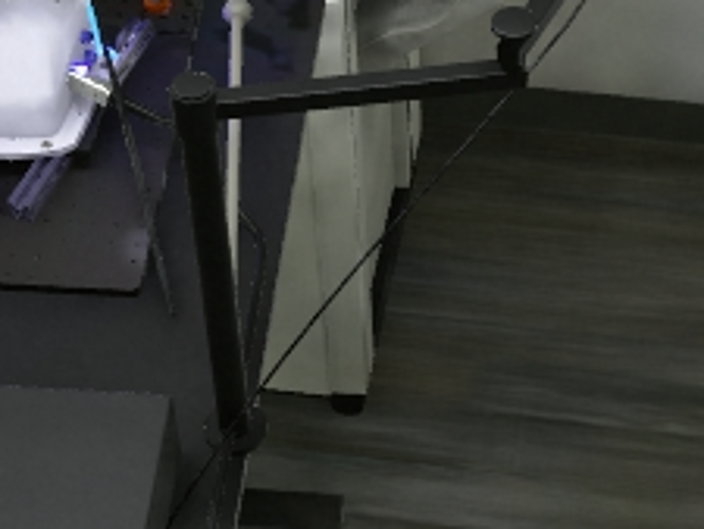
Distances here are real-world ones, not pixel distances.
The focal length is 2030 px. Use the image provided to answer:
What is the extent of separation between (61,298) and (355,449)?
1.21 metres

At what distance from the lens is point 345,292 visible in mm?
2986

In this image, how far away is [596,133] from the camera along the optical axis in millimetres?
3701

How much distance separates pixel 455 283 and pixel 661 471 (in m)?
0.51

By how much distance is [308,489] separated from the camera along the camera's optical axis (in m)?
3.21

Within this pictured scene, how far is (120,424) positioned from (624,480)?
146.1cm

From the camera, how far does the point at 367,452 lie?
3.26m

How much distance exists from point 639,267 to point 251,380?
5.154ft

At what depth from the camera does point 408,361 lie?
337.4 centimetres

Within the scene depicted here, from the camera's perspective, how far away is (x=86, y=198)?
2.19m

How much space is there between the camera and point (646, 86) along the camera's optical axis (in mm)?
3598

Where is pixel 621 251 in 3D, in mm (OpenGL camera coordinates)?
(466, 22, -3515)

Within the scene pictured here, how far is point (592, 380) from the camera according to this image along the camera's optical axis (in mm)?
3332

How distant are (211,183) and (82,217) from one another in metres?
0.50

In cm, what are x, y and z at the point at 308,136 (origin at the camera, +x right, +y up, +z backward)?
(-5.9, 17.3, -274.1)

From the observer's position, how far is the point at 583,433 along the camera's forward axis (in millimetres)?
3262

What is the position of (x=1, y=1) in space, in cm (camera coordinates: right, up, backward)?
(-37.1, 27.9, -215.6)
